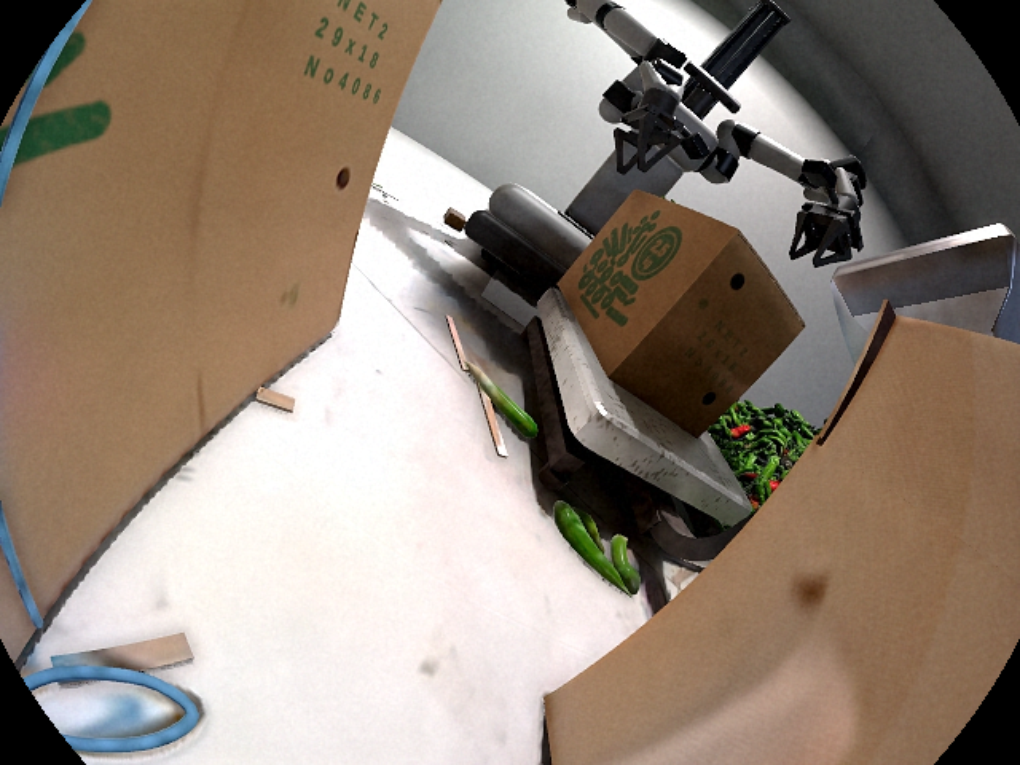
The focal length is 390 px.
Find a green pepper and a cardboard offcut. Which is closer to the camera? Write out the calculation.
Green pepper: at (517, 416), depth ≈ 40.5 cm
Cardboard offcut: at (156, 654), depth ≈ 8.6 cm
Depths: 8.6 < 40.5
Closer to the camera: cardboard offcut
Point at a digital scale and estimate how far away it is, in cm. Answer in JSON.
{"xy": [623, 437], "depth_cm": 33.5}
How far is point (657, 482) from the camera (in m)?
0.37
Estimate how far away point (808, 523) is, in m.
0.13
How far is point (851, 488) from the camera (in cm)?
11.6
